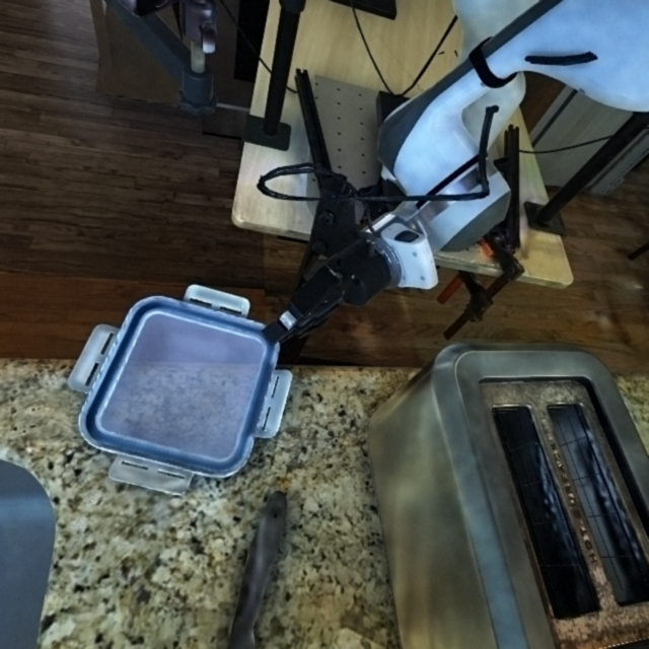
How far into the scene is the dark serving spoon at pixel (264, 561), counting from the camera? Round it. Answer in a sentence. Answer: It's 41 cm away.
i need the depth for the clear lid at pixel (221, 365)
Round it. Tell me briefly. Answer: About 49 cm from the camera.
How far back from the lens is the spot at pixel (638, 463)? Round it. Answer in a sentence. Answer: I'd estimate 36 cm.
